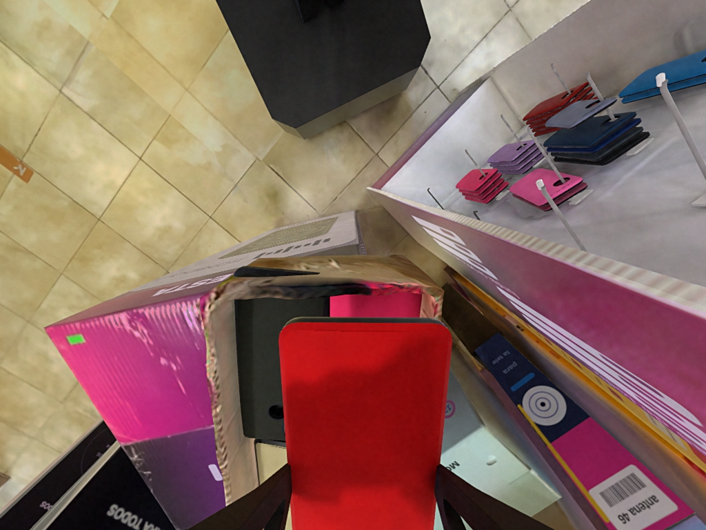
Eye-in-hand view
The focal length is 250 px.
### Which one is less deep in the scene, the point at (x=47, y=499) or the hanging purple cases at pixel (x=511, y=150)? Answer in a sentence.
Of the two, the point at (x=47, y=499) and the hanging purple cases at pixel (x=511, y=150), the one nearest the camera is the hanging purple cases at pixel (x=511, y=150).

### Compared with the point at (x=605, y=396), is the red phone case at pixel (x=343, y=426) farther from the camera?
no

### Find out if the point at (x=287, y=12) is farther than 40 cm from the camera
yes

